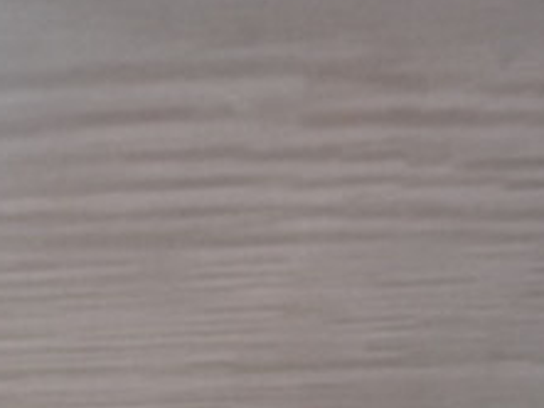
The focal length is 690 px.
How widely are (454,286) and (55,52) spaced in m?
0.067

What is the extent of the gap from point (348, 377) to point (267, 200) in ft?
0.121

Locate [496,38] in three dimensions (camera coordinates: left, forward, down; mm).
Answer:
(-26, 91, -19)

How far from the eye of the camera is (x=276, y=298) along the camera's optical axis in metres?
0.105

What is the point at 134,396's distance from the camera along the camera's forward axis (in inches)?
4.40

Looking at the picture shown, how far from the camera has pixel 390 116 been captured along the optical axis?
0.307ft

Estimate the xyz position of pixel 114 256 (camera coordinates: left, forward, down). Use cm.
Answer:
(2.3, 9.8, 0.8)

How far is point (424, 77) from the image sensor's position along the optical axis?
9.2 centimetres

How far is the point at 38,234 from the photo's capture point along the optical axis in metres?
0.095

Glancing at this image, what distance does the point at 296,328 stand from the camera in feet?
0.356

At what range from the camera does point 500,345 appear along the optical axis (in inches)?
4.53

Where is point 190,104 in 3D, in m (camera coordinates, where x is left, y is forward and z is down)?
(0.011, 0.089, -0.012)

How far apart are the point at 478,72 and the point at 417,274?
0.099 feet

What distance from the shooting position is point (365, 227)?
10.1 centimetres

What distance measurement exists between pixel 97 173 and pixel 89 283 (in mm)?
18

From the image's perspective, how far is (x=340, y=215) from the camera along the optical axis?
100 millimetres
